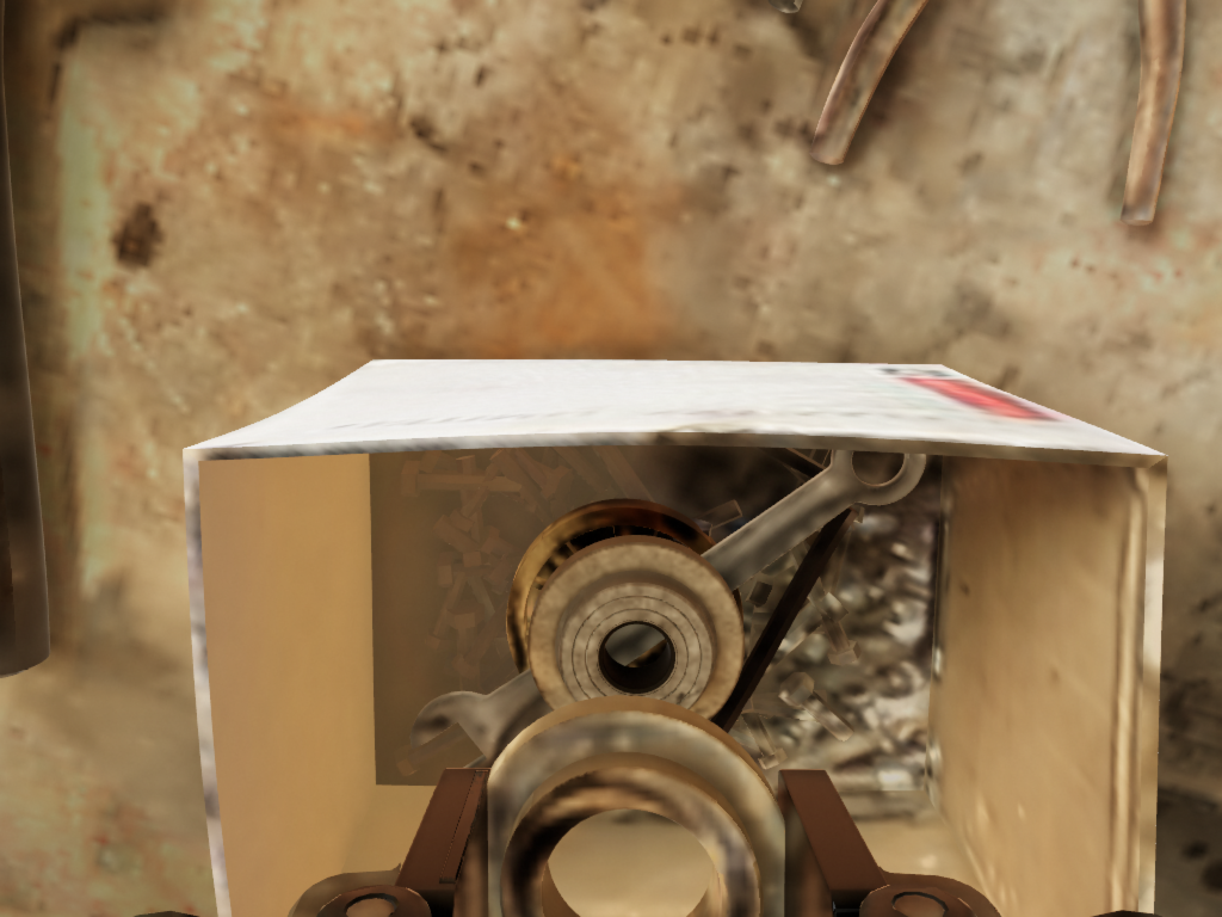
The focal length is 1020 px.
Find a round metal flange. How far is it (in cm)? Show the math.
Pixel: (676, 577)
Edge pixels: (531, 619), (743, 631)
Size in the image = √((743 - 531)² + (631 - 619)²) = 212 px
Actual size ≈ 5.6 cm
Distance from the camera = focal length × actual size / size in the image = 1020 × 5.6 / 212 = 26.9 cm
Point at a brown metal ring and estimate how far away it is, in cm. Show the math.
Pixel: (739, 838)
Edge pixels: (488, 805), (777, 805)
Size in the image = 777 - 488 = 289 px
Actual size ≈ 4.0 cm
Distance from the camera = focal length × actual size / size in the image = 1020 × 4.0 / 289 = 14.1 cm
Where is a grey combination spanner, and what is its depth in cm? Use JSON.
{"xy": [835, 479], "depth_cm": 27.2}
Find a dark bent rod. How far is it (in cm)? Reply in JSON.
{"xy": [733, 705], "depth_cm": 29.4}
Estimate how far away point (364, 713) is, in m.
0.298
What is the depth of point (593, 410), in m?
0.206
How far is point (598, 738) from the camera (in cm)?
14.0
